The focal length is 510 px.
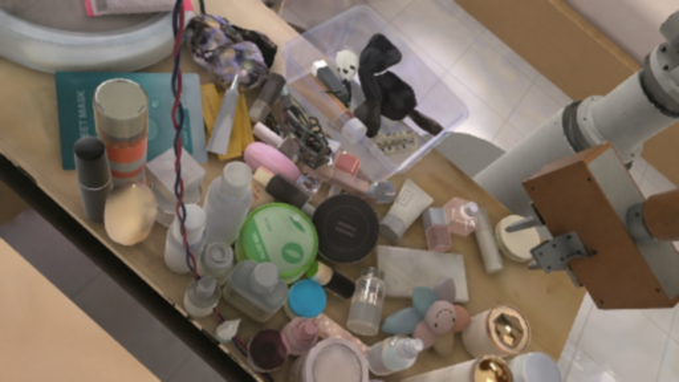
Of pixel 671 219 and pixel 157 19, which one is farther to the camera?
pixel 157 19

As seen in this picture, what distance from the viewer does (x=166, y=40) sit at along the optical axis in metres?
0.71

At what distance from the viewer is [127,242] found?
22.37 inches

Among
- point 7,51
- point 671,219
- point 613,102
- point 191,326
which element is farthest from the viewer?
point 613,102

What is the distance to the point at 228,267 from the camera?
573 millimetres

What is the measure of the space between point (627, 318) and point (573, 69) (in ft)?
3.29

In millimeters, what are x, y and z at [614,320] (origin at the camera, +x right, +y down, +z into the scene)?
(941, 442, 1729)

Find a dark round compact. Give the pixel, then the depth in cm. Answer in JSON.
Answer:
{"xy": [349, 222], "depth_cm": 67.1}

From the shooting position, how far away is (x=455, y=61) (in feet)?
6.69

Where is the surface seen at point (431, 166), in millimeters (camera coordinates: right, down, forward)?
(148, -39, 814)

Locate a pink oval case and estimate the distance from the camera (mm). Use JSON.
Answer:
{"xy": [264, 155], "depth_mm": 679}

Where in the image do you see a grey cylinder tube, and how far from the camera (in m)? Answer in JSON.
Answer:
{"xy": [495, 260], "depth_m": 0.744}

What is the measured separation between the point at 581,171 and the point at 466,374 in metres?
0.22

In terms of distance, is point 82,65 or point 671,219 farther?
point 82,65

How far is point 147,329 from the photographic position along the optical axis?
1.23m

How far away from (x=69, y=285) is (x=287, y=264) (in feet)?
2.79

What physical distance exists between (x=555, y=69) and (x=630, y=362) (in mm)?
1177

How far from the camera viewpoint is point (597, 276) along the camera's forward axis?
20.02 inches

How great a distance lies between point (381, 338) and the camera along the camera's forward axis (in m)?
0.66

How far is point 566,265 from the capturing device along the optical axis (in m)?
0.54
